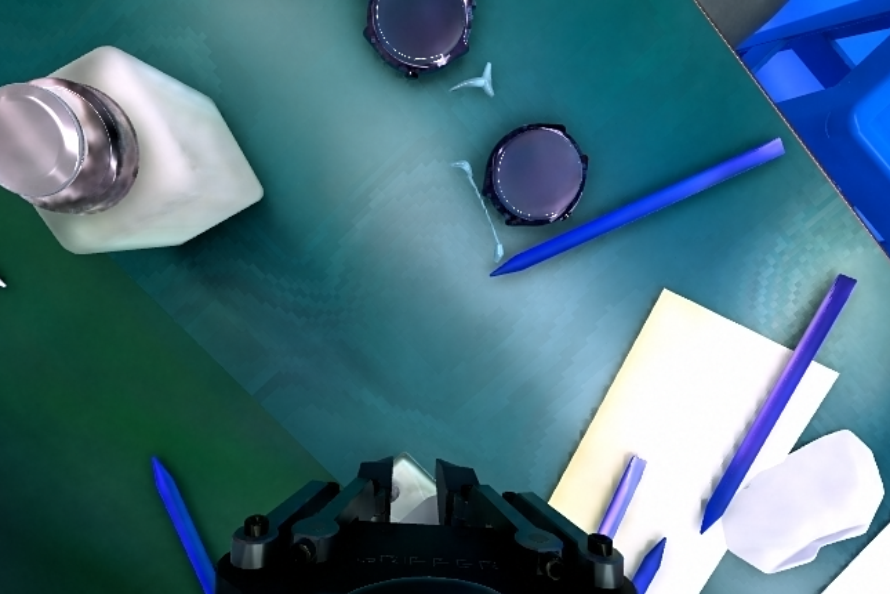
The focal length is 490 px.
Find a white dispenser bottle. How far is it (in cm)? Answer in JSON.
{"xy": [181, 188], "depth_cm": 16.4}
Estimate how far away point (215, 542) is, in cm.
27.8
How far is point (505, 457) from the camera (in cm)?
26.7
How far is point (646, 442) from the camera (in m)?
0.262
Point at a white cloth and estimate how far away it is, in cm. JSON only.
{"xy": [810, 511], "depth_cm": 25.6}
